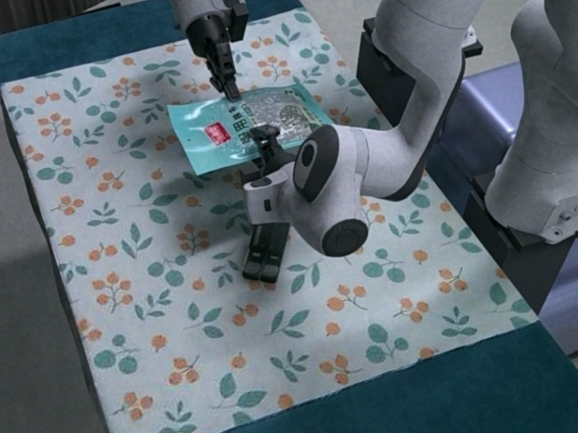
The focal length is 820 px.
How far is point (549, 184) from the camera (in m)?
1.348
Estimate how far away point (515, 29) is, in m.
1.263
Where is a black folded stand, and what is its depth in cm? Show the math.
Location: (272, 237)
Endpoints: (248, 246), (283, 254)
Apparent size = sqrt((283 - 248)^2 + (254 - 246)^2) = 36 px
Real size: about 6.3 cm
Distance from the camera = focal length * real size / apparent size = 820 * 6.3 / 36 = 143.5 cm
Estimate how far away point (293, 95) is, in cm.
150.5
